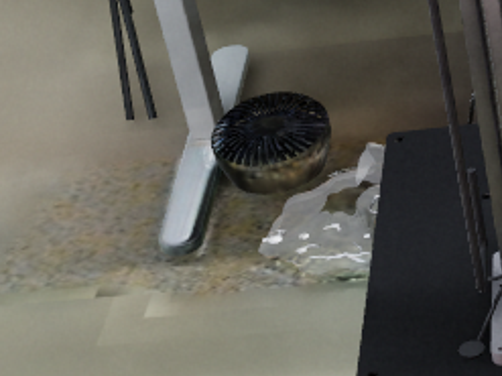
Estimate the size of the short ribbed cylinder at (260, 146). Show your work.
Physical span ≈ 20.6 cm
Opposite edges: (215, 162), (330, 124)
Span in the image = √((330 − 215)² + (162 − 124)²) = 121 px
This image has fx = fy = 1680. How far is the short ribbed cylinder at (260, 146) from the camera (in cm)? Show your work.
Distance = focal length × physical span ÷ span in the image = 1680 × 20.6 ÷ 121 = 286.0 cm
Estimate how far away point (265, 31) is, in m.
3.373
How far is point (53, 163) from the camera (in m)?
3.067
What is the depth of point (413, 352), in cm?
184.4
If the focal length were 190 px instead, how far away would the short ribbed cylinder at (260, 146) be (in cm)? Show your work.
Distance = focal length × physical span ÷ span in the image = 190 × 20.6 ÷ 121 = 32.3 cm
